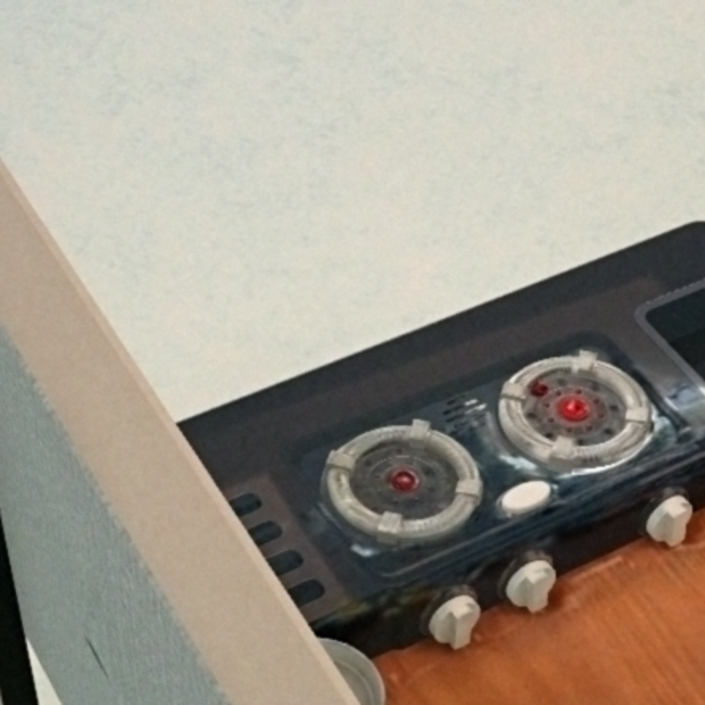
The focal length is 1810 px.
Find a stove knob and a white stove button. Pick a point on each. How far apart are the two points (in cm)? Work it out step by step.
Stove knob: at (527, 593), depth ≈ 97.8 cm
White stove button: at (537, 491), depth ≈ 99.4 cm
Offset across the image ≈ 5.4 cm
Depth offset = 99.4 - 97.8 = 1.6 cm
Straight-line distance = √(offset across the image² + depth offset²) = √(5.4² + 1.6²) = 5.6 cm
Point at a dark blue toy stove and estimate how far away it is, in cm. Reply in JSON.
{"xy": [362, 531], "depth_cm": 96.9}
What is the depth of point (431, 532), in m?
0.965
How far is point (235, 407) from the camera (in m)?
1.029
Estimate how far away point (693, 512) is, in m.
1.047
